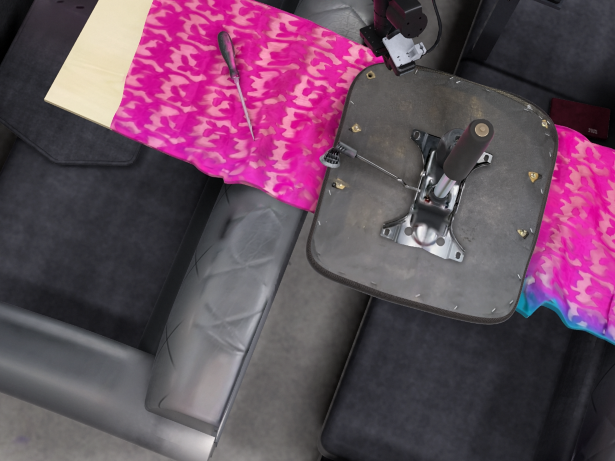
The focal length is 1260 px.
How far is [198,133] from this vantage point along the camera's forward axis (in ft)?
8.440

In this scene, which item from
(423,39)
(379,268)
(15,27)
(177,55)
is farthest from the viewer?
(423,39)

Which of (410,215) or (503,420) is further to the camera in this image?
(503,420)

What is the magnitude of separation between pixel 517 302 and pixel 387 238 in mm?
287

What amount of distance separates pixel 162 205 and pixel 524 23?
3.368 feet

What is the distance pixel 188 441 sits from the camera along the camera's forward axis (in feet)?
8.492

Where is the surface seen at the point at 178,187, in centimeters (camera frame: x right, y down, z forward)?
(-30.1, -10.2, 294.1)

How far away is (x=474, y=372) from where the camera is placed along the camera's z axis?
9.484ft

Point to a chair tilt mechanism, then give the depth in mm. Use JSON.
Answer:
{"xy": [448, 171], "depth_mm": 2294}

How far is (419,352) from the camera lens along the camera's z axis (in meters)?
2.892

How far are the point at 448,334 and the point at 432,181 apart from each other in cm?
55.0

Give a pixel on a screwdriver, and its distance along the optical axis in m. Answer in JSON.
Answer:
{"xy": [229, 54], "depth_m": 2.598}

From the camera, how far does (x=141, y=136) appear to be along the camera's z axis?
256.4 centimetres

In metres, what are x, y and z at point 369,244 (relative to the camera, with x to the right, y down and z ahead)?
(0.122, 0.027, 2.478)

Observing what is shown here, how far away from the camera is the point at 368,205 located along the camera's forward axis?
98.35 inches

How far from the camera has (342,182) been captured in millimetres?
2504

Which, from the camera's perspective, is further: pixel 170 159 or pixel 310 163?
pixel 170 159

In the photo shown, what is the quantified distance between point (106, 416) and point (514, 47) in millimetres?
1370

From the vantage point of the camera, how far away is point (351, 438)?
2818 millimetres
